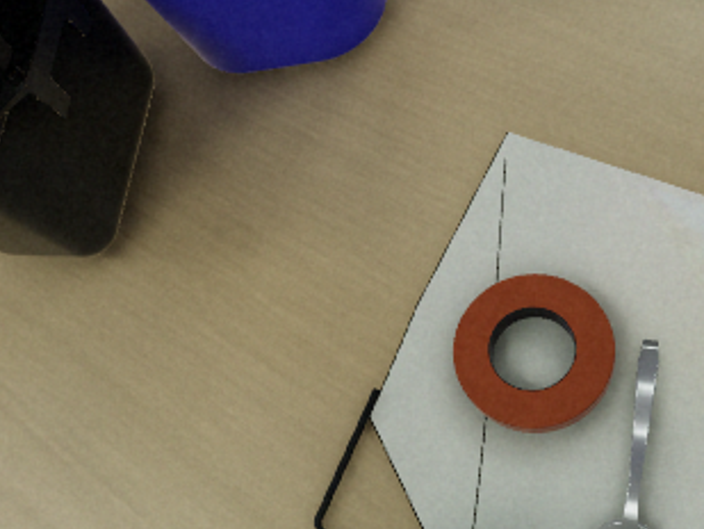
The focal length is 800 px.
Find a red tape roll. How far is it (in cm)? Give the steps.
Pixel: (593, 356)
Edge pixels: (453, 353), (614, 353)
Size in the image = 614 - 453 = 161 px
Real size ≈ 9.0 cm
Depth = focal length · real size / size in the image = 800 · 9.0 / 161 = 44.7 cm
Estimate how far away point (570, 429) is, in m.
0.46
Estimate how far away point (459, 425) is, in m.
0.47
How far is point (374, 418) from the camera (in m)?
0.49
